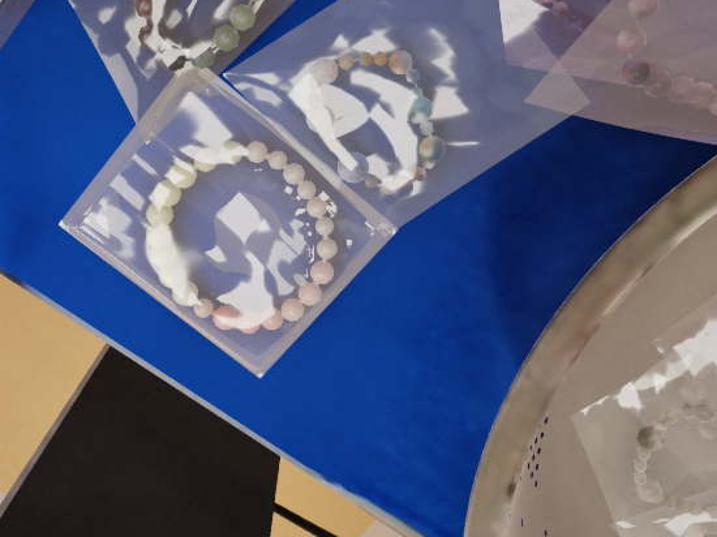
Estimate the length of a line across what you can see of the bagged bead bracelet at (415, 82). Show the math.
Actual size ≈ 7.2 cm
Opposite edges: (307, 153), (501, 26)
Apparent size = √((501 − 307)² + (153 − 26)²) = 232 px
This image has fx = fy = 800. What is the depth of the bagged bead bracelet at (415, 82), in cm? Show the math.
Distance = focal length × actual size / apparent size = 800 × 7.2 / 232 = 24.8 cm
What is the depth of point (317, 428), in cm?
29.7
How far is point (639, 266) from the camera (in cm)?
19.2
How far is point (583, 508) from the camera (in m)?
0.30
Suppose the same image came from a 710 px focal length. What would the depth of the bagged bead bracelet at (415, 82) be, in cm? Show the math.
Distance = focal length × actual size / apparent size = 710 × 7.2 / 232 = 22.0 cm
